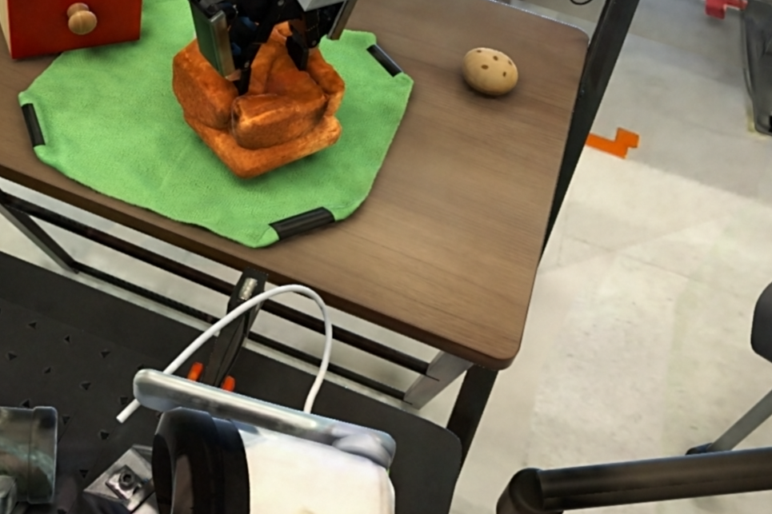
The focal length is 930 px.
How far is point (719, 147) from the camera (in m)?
1.995
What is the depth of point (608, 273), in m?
1.680
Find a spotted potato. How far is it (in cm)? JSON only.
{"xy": [484, 66], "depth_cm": 85.0}
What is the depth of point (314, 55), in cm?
74.5
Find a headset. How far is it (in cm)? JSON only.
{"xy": [250, 498], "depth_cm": 36.3}
